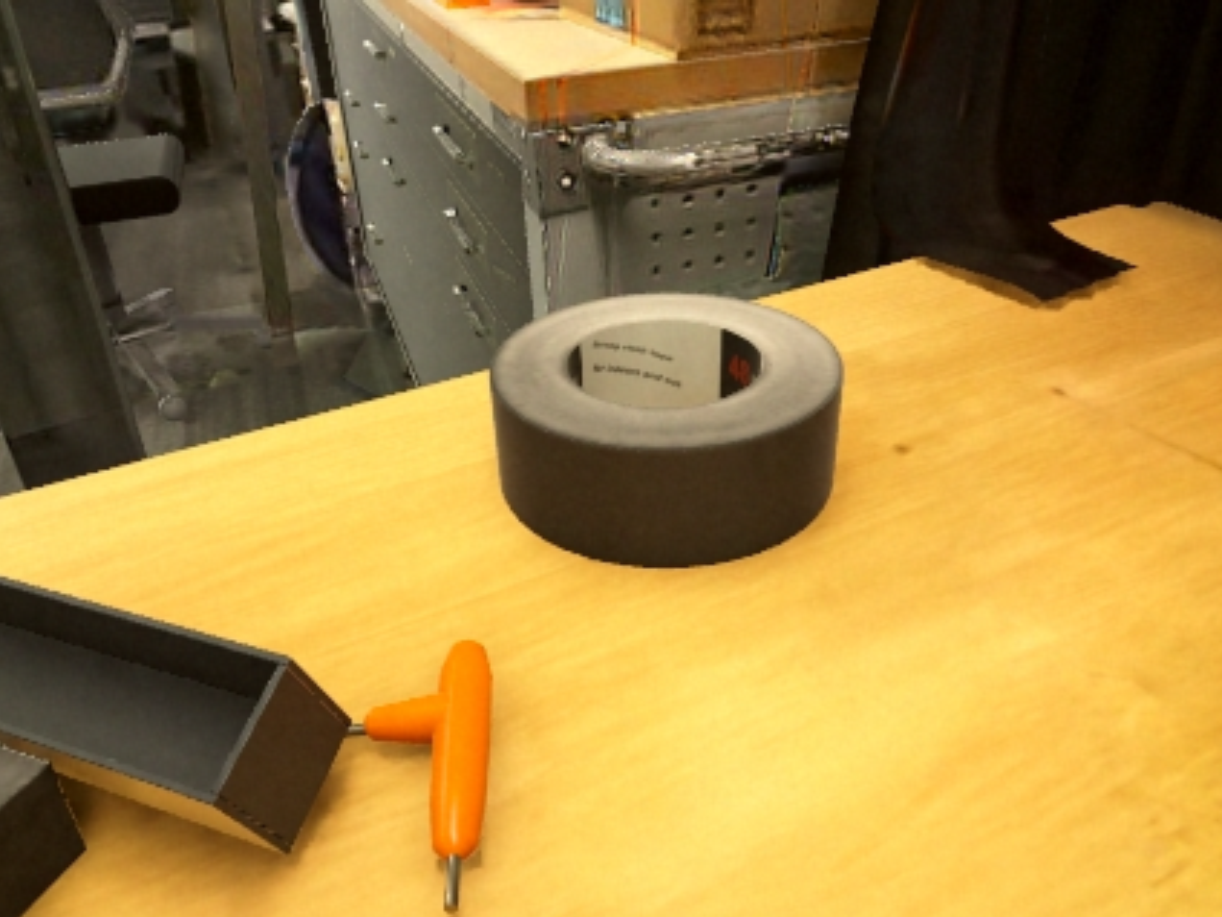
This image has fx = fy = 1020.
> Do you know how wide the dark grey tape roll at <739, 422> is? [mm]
116 mm, roughly.
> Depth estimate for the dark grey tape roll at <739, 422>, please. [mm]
That's 324 mm.
